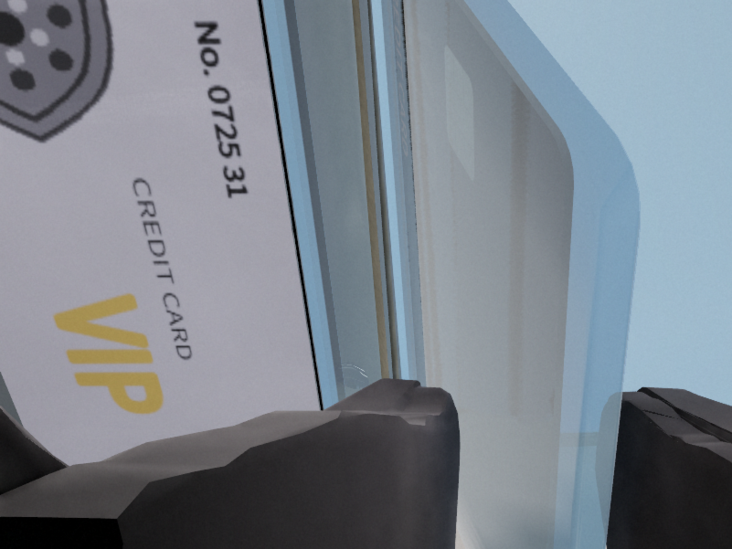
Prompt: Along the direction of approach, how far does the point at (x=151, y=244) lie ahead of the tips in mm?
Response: 28

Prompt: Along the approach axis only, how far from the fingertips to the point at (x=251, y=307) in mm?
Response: 28

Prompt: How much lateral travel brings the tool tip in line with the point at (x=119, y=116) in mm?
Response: 45 to the left

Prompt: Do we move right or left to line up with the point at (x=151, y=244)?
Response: left

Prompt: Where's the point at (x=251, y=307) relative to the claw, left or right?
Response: left

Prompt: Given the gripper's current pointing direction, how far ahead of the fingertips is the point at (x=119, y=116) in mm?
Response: 29

